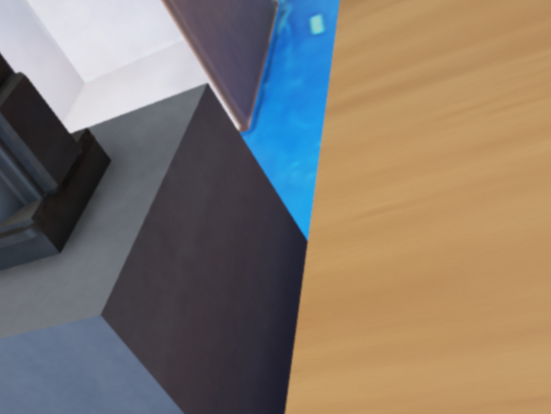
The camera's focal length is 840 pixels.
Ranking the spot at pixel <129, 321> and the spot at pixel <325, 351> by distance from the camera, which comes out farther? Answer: The spot at pixel <129, 321>.
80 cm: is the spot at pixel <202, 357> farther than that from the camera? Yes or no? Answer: No.
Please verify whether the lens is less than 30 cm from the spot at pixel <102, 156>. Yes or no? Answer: No.
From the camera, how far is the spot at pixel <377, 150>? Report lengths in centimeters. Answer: 19.0 cm.
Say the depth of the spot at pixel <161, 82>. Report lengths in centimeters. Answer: 206.7 cm.
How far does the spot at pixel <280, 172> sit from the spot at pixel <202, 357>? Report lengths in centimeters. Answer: 121.4 cm.
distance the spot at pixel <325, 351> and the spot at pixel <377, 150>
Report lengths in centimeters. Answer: 5.2 cm.
